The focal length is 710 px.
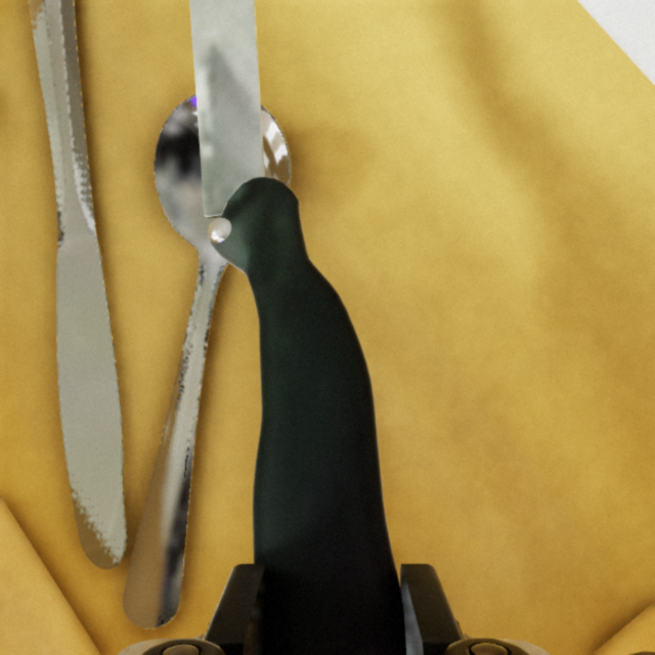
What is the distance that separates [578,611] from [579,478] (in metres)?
0.037

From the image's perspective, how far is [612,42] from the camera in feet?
0.774

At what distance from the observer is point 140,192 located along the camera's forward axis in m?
0.224

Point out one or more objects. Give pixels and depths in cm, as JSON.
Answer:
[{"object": "spoon", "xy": [179, 193], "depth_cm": 21.9}, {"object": "table knife", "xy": [79, 322], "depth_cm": 21.2}, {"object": "kitchen knife", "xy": [314, 530], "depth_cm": 13.0}]

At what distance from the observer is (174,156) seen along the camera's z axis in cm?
21.7

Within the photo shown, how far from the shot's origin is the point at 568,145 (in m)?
0.228

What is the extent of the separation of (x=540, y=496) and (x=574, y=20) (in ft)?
0.513

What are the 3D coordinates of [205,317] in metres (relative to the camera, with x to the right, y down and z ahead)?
(-0.036, -0.003, 0.210)

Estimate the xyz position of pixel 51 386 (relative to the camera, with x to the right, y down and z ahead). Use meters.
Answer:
(-0.082, 0.018, 0.212)

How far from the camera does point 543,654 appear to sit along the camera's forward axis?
0.328 ft

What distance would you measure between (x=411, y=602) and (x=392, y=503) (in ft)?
0.310

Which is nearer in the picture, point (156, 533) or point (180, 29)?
point (156, 533)

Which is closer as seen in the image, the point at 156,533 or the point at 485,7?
the point at 156,533

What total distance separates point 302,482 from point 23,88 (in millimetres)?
173

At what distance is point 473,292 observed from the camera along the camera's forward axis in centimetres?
21.9

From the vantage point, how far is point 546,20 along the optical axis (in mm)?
237

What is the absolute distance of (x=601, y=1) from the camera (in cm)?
9.1

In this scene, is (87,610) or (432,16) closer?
(87,610)
